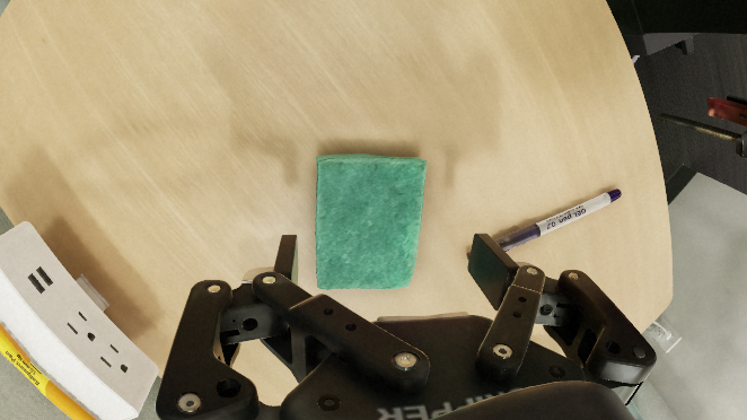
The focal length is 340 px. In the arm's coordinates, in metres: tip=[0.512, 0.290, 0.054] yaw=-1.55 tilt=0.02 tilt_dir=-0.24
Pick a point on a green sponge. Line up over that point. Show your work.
Green sponge: at (380, 197)
Going straight down, the gripper lands at: (376, 223)
Offset right in the image: about 0.002 m
Offset up in the image: about 0.015 m
Image right, in the arm's axes = (cos(yaw), sin(yaw)) = (cos(-1.55), sin(-1.55)) = (0.021, -1.000)
Image up, in the arm's axes = (-sin(yaw), cos(yaw)) = (1.000, 0.021)
Move = offset right * image right + offset up * image up = 0.002 * (0.021, -1.000) + 0.015 * (1.000, 0.021) = (0.015, -0.002) m
New position = tip + move = (0.512, 0.290) + (0.015, -0.002) = (0.527, 0.288) m
Length of the move = sqrt(0.015^2 + (-0.002)^2) = 0.015 m
Lined up already (within 0.02 m)? 0.015 < 0.02, so yes
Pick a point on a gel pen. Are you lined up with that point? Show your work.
Gel pen: at (542, 225)
Going straight down, the gripper lands at: (376, 223)
Offset right in the image: about 0.123 m
Offset up in the image: about -0.007 m
Image right, in the arm's axes = (cos(yaw), sin(yaw)) = (cos(-1.55), sin(-1.55)) = (0.021, -1.000)
Image up, in the arm's axes = (-sin(yaw), cos(yaw)) = (1.000, 0.021)
Move = offset right * image right + offset up * image up = 0.123 * (0.021, -1.000) + (-0.007) * (1.000, 0.021) = (-0.004, -0.123) m
New position = tip + move = (0.512, 0.290) + (-0.004, -0.123) = (0.508, 0.167) m
Length of the move = sqrt((-0.004)^2 + (-0.123)^2) = 0.123 m
Lined up (within 0.02 m)? 0.123 >= 0.02, so no
